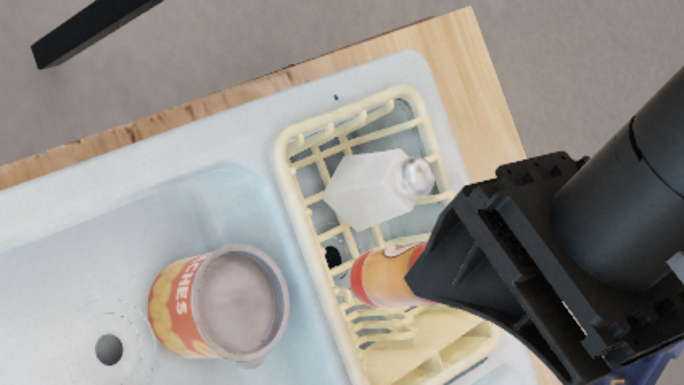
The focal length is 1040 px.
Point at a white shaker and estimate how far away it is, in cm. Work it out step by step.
Location: (370, 179)
Edges: (365, 153), (391, 218)
Span in the image = sqrt((391 - 365)**2 + (218 - 153)**2) = 70 px
Physical span ~ 4.7 cm
Distance from the camera = focal length * physical span / span in the image = 1040 * 4.7 / 70 = 69.8 cm
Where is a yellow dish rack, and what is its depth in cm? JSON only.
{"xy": [407, 368], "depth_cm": 64.3}
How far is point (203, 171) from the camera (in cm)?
59.1
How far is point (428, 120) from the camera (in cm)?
67.9
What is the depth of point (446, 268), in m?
0.512
